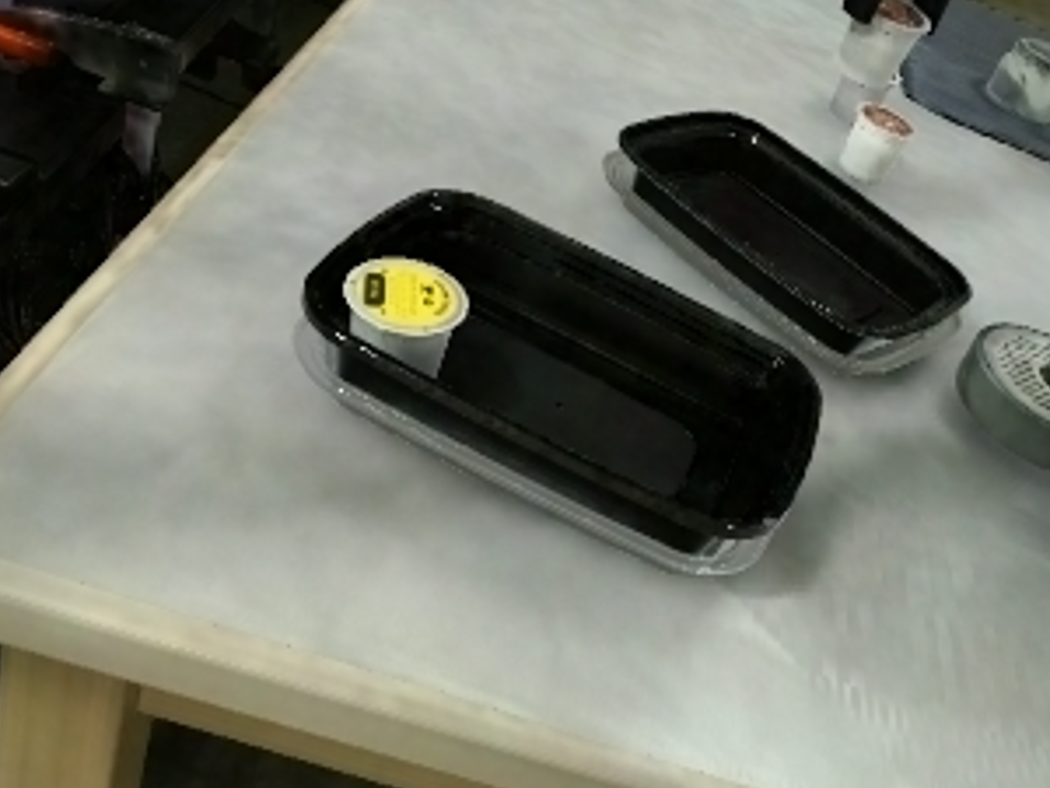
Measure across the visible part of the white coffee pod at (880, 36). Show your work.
Real span ≈ 5.9 cm
Edge pixels: (849, 76), (909, 0)
Span in pixels = √((909 − 849)² + (76 − 0)²) = 97 px
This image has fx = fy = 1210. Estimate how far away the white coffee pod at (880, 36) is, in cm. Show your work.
Distance = focal length × real span / span in pixels = 1210 × 5.9 / 97 = 73.6 cm
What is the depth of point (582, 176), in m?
0.76
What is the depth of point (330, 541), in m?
0.46
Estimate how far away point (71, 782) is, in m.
0.49
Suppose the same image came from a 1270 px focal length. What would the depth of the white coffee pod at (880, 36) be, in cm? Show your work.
Distance = focal length × real span / span in pixels = 1270 × 5.9 / 97 = 77.2 cm
